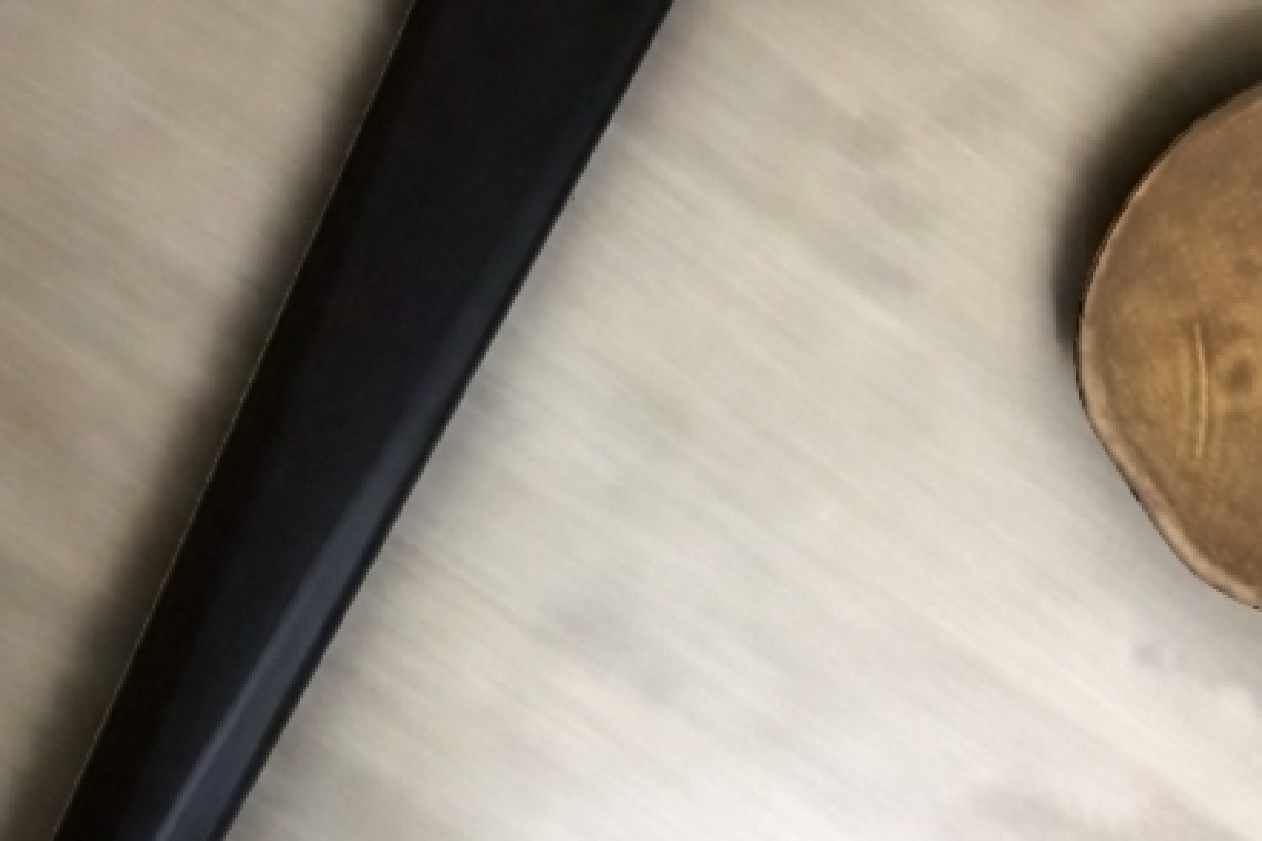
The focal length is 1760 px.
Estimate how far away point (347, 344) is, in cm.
23.2
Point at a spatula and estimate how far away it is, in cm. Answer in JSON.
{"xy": [430, 278], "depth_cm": 23.0}
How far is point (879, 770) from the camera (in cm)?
26.5
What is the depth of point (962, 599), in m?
0.257
